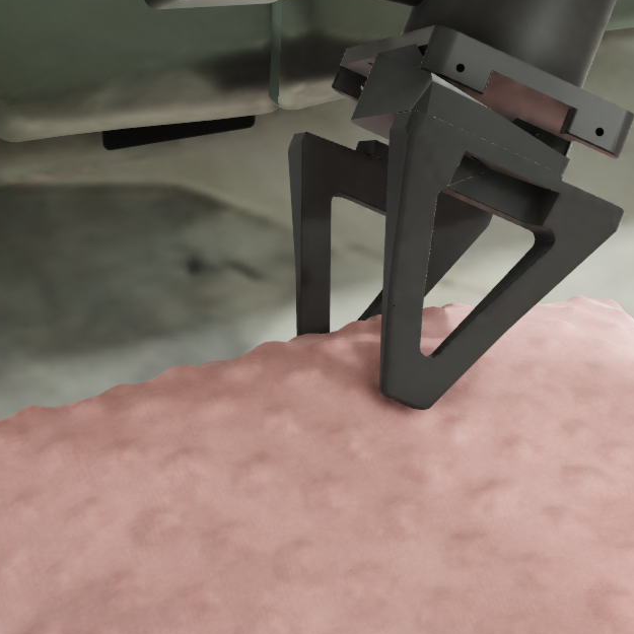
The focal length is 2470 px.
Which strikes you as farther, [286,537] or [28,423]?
[28,423]

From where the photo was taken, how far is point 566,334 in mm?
748

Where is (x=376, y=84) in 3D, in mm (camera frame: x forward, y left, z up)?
(726, -18, 68)

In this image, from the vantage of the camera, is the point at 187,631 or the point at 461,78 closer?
the point at 187,631

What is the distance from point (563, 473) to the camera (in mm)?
687

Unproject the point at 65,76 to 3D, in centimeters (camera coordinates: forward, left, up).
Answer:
(119.4, 12.2, 11.6)

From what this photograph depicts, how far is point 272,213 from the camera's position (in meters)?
1.242

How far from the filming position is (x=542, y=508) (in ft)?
2.209

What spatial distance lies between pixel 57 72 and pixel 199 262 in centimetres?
11.7

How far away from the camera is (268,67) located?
1.215m

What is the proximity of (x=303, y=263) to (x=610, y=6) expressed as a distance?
4.95 inches

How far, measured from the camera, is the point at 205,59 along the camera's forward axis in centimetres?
119.9

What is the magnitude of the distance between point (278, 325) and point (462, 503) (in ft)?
1.741

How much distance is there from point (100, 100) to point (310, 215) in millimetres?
451

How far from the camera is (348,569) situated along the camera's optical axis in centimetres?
65.5

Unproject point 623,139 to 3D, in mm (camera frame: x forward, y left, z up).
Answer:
(706, -87, 51)

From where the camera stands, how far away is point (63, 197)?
1.246 metres

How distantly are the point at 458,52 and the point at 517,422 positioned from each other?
106mm

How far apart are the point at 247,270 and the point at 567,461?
541mm

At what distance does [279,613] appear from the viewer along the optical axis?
64.6 cm
